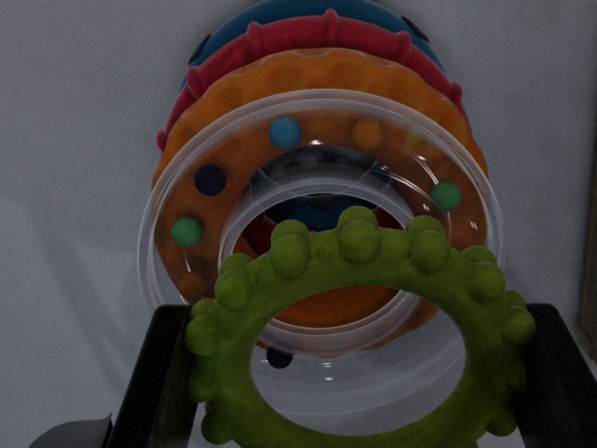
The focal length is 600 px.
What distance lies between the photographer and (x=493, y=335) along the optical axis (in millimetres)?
106

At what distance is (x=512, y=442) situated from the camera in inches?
11.77

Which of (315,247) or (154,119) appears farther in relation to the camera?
(154,119)

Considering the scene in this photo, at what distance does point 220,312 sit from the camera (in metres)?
0.107

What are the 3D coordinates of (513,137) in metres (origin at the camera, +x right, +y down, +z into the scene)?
(0.080, -0.032, 0.220)

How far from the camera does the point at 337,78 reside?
0.134m

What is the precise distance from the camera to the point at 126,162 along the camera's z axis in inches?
8.81

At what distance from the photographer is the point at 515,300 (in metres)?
0.109

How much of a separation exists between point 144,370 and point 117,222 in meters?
0.146

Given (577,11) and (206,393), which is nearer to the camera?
(206,393)

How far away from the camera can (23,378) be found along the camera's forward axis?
0.274 metres

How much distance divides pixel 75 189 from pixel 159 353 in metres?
0.144

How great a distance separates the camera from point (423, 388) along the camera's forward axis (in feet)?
0.920

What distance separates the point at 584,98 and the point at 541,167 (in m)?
0.029

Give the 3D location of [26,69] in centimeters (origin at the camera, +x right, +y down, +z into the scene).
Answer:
(-9.3, -5.3, 20.7)

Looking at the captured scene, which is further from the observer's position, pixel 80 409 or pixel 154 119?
pixel 80 409

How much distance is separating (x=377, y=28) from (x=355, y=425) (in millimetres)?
202

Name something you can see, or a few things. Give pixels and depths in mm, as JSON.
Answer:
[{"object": "light green ring", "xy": [479, 321], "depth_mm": 105}]
